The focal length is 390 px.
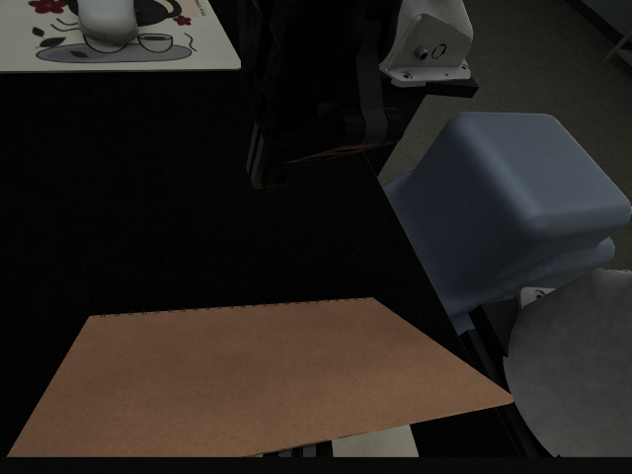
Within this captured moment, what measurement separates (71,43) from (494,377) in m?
0.529

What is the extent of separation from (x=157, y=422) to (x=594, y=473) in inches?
6.55

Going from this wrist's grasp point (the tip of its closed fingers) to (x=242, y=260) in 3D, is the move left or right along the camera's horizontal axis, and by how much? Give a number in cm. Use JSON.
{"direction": "left", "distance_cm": 5.4}

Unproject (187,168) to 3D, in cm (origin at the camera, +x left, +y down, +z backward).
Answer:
(12.1, -6.4, -36.5)

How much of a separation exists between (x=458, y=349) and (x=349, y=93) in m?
0.276

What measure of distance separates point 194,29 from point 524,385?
526 mm

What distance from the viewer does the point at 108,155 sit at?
13.71 inches

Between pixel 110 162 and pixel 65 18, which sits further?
pixel 65 18

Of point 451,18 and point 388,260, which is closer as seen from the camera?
point 388,260

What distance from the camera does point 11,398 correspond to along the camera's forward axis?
230 mm

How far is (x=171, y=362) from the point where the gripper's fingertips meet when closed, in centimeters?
8.0

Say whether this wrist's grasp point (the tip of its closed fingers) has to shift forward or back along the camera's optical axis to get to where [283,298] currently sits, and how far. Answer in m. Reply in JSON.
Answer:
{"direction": "forward", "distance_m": 0.139}

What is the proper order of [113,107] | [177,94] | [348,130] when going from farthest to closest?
[177,94]
[113,107]
[348,130]

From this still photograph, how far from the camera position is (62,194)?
1.031 ft

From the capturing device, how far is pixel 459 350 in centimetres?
33.7

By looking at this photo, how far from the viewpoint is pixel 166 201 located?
0.338 metres

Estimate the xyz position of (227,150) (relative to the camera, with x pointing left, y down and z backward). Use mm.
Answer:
(89, -87, -393)

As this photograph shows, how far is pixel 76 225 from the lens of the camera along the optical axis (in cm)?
30.3

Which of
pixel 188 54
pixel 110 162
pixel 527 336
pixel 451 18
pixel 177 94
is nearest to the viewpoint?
pixel 527 336

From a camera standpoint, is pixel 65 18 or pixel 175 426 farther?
pixel 65 18

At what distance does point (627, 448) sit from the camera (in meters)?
0.259

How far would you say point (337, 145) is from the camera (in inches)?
5.08

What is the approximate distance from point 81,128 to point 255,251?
0.650 feet

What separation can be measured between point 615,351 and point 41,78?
528 mm

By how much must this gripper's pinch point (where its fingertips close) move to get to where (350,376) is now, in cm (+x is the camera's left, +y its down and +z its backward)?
(-2.5, -2.1, -2.6)

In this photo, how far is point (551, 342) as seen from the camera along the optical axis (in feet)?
0.978

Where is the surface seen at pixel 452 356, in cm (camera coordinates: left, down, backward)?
(-8.2, 7.2, -23.3)
